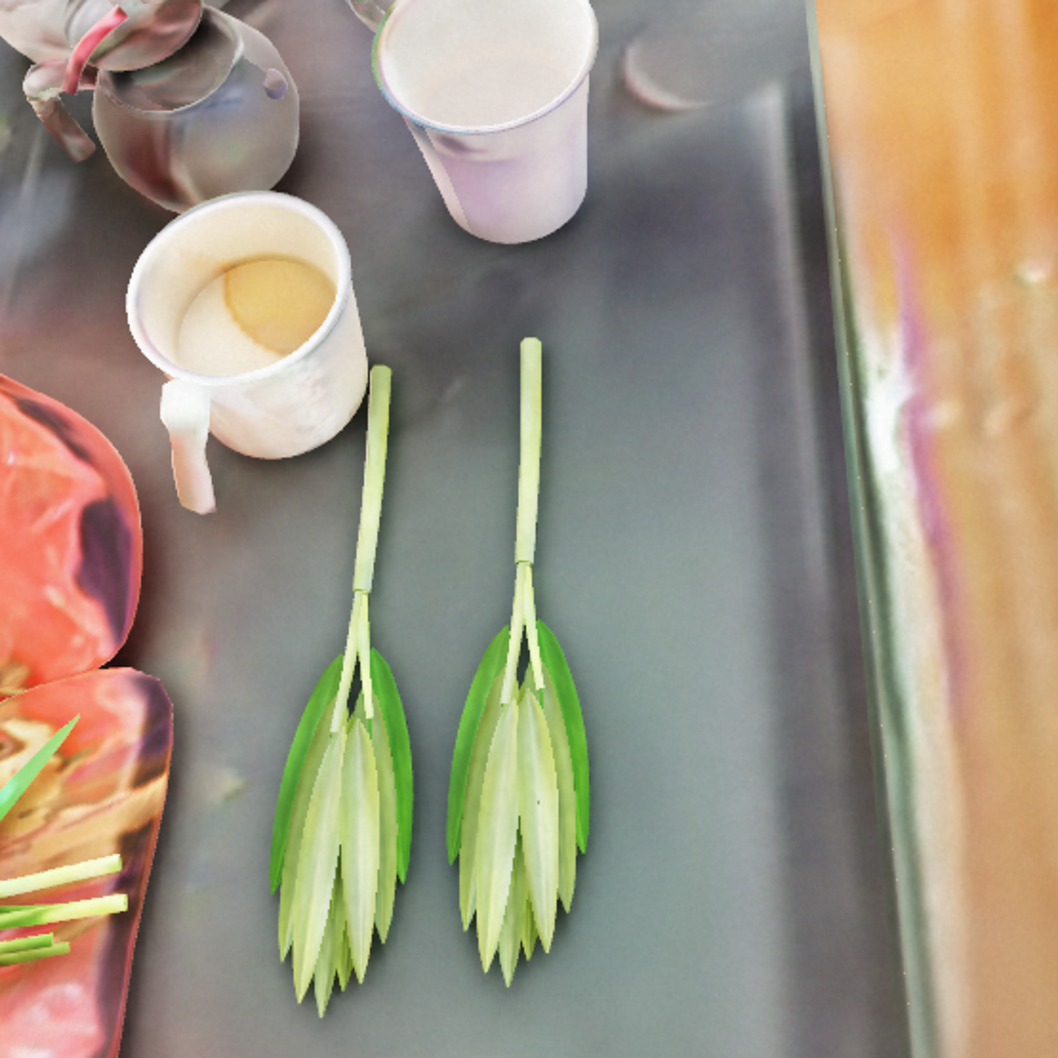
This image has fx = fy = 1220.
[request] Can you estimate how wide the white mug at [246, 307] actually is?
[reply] About 69 millimeters across.
